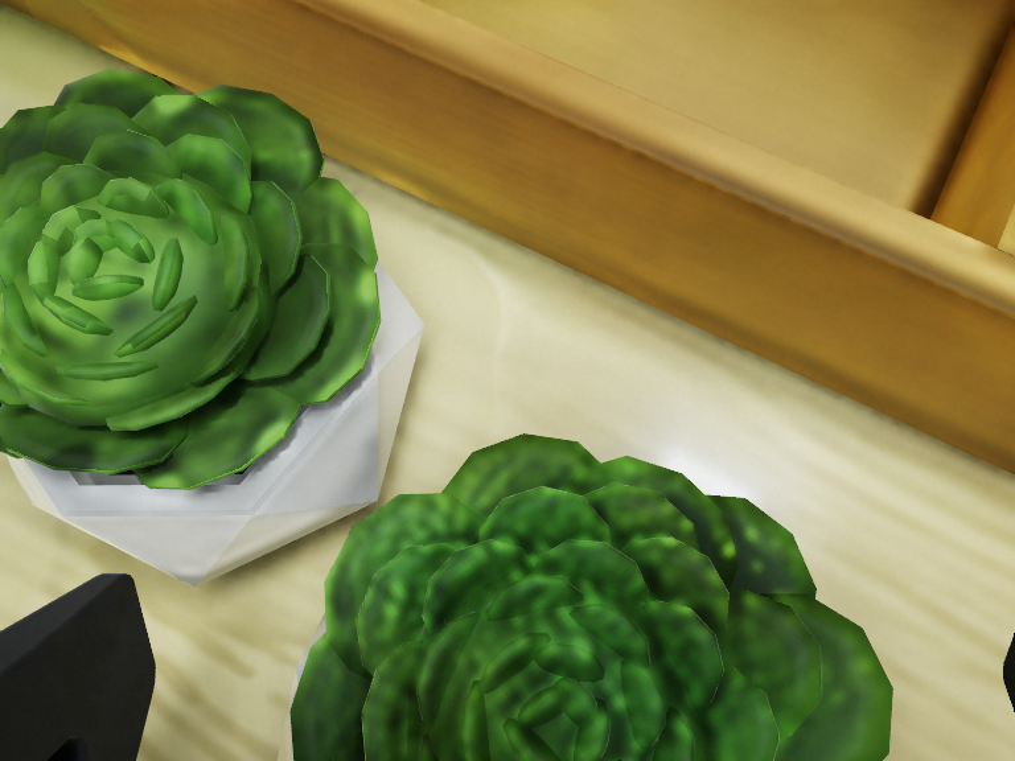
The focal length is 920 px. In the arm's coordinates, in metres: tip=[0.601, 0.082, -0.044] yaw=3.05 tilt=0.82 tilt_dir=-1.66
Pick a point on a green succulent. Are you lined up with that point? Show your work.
Green succulent: pixel (217, 414)
Going straight down, the gripper lands at: (573, 626)
Error right in the picture ≈ -0.047 m
Error up in the picture ≈ 0.029 m
Picture right, in the arm's axes = (cos(yaw), sin(yaw)) = (cos(3.05), sin(3.05)) = (-0.996, 0.091)
Picture up, in the arm's axes = (-sin(yaw), cos(yaw)) = (-0.091, -0.996)
Move = error right · picture right + error up · picture up = -0.047 · (-0.996, 0.091) + 0.029 · (-0.091, -0.996) = (0.044, -0.033) m
Target = tip + move = (0.601, 0.082) + (0.044, -0.033) = (0.645, 0.049) m
Length of the move = √(0.044² + (-0.033)²) = 0.055 m
Lined up (within 0.02 m)? 0.055 ≥ 0.02, so no
